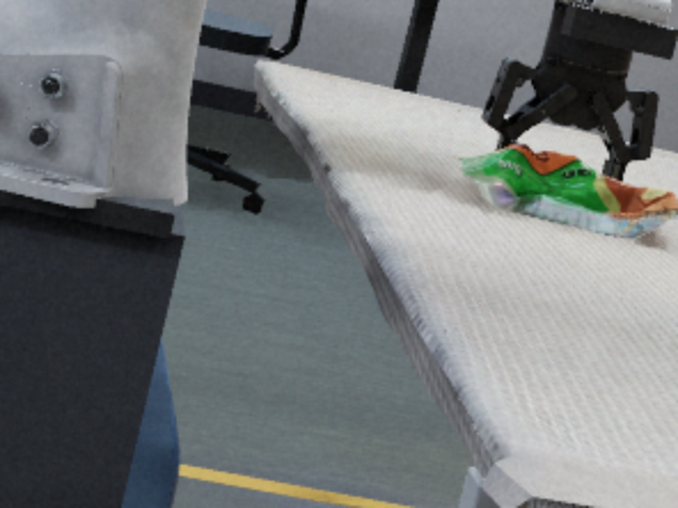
Prompt: Find the distance between the point at x=436, y=326 and the point at x=640, y=330.
A. 18 centimeters
B. 50 centimeters
C. 30 centimeters
Response: A

Prompt: What is the distance between the point at x=585, y=410 and the point at x=159, y=255, measured point to point?
A. 14 centimeters
B. 31 centimeters
Response: B

Prompt: What's the distance between the point at x=390, y=154 and the point at x=101, y=234?
A. 53 centimeters
B. 11 centimeters
C. 116 centimeters
D. 24 centimeters
Response: A

Prompt: What depth would a depth sensor at the camera report for the point at x=640, y=330?
A. 117 centimeters
B. 61 centimeters
Response: A

Prompt: Is the point at x=390, y=154 more remote from the camera than the point at x=385, y=291?
A. Yes
B. No
Response: A

Prompt: Between the point at x=101, y=234 and the point at x=585, y=410, what's closest to the camera?
A. the point at x=101, y=234
B. the point at x=585, y=410
Response: B

